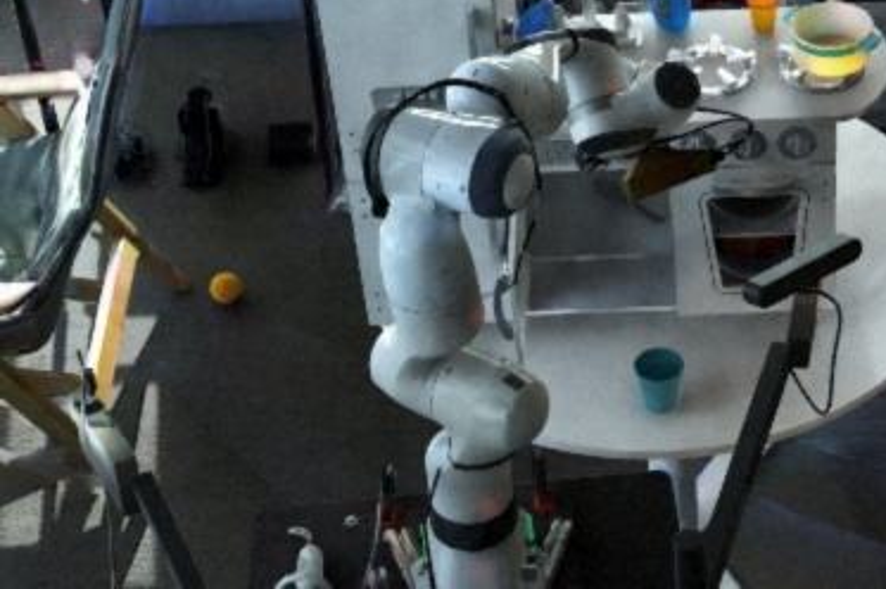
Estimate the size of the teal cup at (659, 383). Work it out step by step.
Real size ≈ 10.4 cm
Edges: (659, 346), (659, 412)
Apparent size = 412 - 346 = 66 px
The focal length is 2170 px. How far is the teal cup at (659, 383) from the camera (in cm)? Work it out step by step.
Depth = focal length × real size / apparent size = 2170 × 10.4 / 66 = 341.9 cm
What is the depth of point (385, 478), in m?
3.110
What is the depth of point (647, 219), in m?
3.498
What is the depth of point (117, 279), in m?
4.629
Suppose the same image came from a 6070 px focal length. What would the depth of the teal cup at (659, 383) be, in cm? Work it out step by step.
Depth = focal length × real size / apparent size = 6070 × 10.4 / 66 = 956.5 cm
